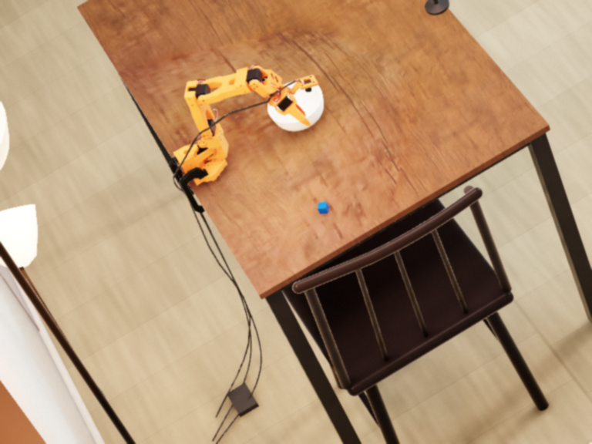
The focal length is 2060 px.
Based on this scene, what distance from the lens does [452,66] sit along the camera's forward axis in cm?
479.7

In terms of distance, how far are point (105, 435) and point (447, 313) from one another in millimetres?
1147

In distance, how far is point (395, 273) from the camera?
4848 millimetres

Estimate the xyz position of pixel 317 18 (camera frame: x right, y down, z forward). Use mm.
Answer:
(52, -497, 5046)

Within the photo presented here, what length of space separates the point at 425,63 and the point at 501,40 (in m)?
1.089

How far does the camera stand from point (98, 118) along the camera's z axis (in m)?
6.197

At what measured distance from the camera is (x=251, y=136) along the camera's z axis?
4858 mm

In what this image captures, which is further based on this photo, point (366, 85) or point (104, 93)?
point (104, 93)

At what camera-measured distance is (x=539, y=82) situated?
5.722m

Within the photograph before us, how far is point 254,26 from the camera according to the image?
200.75 inches

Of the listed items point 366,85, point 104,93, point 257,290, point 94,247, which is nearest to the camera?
point 257,290

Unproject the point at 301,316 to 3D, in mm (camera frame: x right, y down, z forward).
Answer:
(12, 223, 4861)

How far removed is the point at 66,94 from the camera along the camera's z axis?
6.310 m

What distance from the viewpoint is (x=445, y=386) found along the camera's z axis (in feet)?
16.952

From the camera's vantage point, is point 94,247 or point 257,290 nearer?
point 257,290

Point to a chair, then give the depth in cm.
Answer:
[376,330], 455.0 cm

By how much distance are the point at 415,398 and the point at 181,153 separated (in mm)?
920

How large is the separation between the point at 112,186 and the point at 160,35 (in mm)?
907
